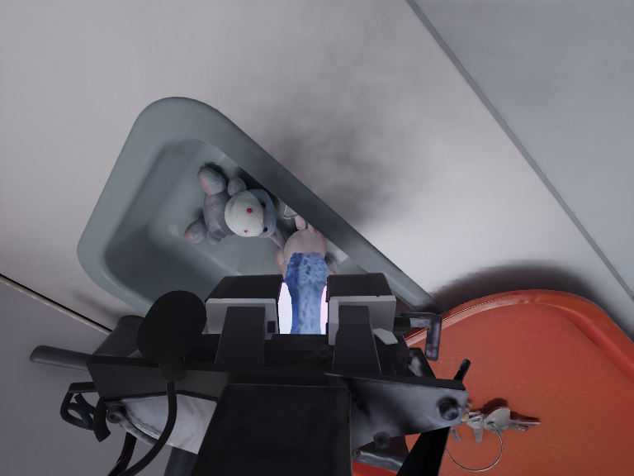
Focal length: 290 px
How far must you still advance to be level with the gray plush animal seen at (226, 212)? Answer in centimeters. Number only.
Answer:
6.5
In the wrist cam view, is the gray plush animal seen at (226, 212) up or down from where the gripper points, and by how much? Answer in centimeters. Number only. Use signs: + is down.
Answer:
-2.5
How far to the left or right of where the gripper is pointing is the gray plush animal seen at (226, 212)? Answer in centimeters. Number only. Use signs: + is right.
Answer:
-5.9
